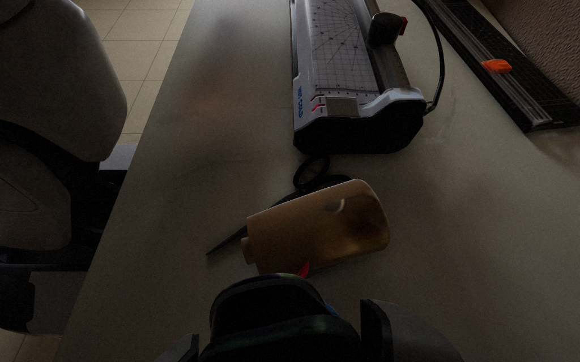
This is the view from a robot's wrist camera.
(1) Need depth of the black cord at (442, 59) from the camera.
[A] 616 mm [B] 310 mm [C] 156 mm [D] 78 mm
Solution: B
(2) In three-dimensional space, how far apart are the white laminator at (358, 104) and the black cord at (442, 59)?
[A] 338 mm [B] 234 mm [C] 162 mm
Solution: C
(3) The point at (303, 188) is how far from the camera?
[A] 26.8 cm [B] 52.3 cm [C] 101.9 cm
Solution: A
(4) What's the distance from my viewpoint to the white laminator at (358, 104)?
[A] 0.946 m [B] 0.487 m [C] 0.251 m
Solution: C
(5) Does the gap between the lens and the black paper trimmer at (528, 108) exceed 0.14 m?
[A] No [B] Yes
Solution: B
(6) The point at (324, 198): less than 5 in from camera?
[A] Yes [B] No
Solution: B
